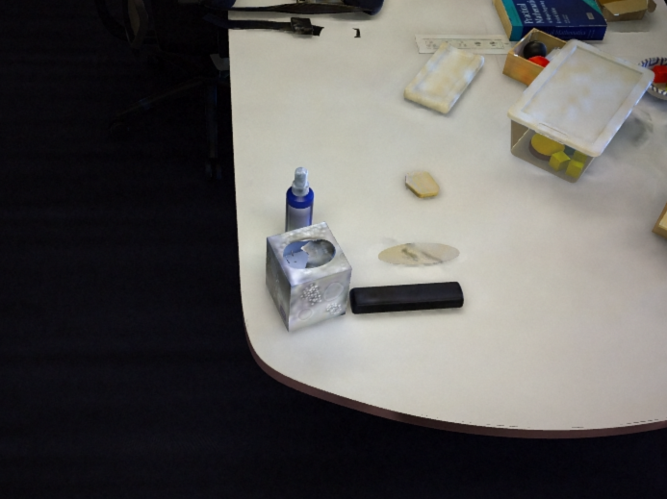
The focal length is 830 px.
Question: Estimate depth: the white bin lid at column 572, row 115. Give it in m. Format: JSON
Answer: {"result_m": 1.71}

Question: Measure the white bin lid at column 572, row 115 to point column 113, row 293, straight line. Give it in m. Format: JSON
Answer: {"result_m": 1.39}

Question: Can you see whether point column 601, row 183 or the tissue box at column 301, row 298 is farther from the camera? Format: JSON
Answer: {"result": "point column 601, row 183"}

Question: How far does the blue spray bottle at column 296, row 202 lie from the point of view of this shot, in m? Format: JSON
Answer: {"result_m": 1.47}

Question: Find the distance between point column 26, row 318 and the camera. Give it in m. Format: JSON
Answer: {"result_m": 2.33}

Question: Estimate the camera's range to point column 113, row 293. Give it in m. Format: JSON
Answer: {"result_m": 2.41}

